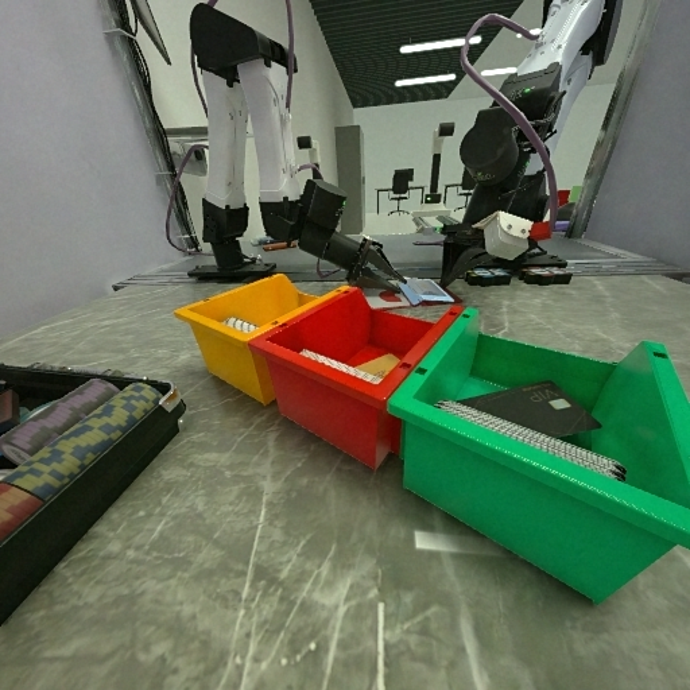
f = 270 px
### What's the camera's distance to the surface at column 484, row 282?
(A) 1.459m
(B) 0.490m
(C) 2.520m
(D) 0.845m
B

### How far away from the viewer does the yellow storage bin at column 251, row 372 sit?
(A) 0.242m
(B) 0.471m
A

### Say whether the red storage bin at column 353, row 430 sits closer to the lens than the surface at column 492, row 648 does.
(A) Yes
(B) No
B

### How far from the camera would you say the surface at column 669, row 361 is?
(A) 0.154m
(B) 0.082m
A

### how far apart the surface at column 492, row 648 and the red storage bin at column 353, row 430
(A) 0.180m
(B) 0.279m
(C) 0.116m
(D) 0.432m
C

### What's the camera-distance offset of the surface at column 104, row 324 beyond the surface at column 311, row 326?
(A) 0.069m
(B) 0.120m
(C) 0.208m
C

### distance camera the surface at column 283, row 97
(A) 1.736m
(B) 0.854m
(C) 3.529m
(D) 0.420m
D

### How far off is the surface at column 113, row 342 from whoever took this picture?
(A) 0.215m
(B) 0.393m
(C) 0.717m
B

